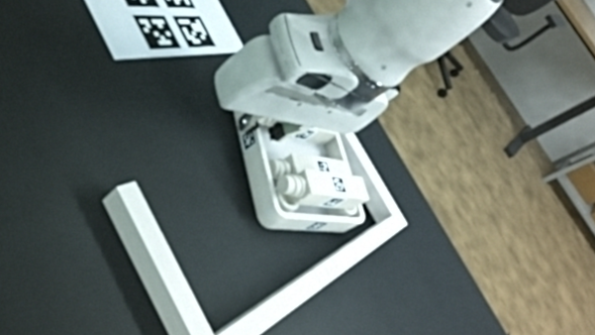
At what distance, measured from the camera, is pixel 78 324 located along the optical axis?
40.8 cm

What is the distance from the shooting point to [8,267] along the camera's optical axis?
1.283 ft

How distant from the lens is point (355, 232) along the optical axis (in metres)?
0.70

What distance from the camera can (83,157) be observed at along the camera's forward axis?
1.562 ft

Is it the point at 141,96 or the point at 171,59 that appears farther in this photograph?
the point at 171,59

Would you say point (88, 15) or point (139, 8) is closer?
point (88, 15)

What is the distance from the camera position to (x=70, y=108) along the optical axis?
490mm

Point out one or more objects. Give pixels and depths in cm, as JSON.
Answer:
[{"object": "white sheet", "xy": [168, 16], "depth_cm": 64.4}]

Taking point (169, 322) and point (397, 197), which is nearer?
point (169, 322)

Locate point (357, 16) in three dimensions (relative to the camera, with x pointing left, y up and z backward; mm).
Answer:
(-53, 133, -465)

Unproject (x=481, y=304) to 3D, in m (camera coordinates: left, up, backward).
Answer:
(-0.282, -0.210, -0.831)

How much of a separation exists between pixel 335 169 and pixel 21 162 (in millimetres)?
364

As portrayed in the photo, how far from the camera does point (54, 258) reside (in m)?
0.42

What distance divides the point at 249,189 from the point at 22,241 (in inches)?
10.08

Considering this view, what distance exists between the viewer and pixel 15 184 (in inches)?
16.62

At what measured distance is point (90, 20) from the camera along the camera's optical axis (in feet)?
1.82

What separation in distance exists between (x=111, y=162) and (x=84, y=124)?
4.4cm

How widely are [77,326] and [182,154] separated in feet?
0.69
